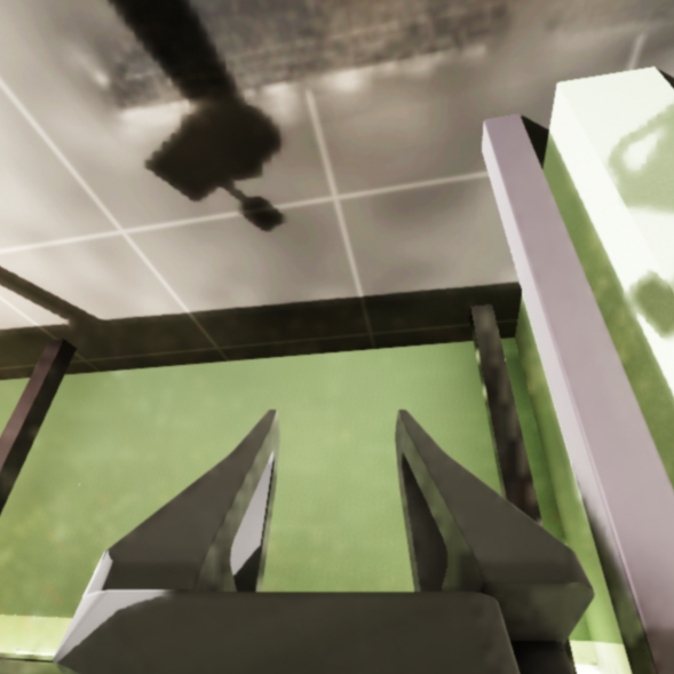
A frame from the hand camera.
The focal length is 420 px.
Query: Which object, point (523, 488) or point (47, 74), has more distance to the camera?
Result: Point (523, 488)
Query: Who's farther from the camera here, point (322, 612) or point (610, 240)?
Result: Point (610, 240)
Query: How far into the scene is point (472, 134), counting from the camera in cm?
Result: 63.8cm
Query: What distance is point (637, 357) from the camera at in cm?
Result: 44.0cm
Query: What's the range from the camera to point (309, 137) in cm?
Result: 65.1cm
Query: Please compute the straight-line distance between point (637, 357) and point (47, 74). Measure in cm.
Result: 83.4cm
